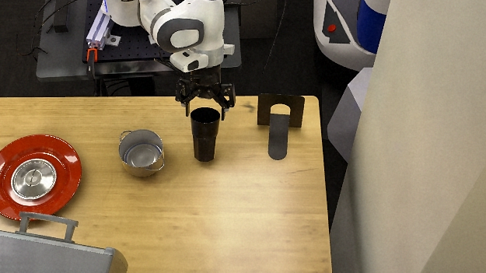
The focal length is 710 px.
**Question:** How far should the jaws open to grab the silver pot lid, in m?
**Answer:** Looks like 0.12 m.

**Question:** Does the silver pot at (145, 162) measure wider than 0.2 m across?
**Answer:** no

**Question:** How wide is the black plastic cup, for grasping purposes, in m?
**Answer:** About 0.06 m, judging by the image.

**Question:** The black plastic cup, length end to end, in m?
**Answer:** close to 0.14 m

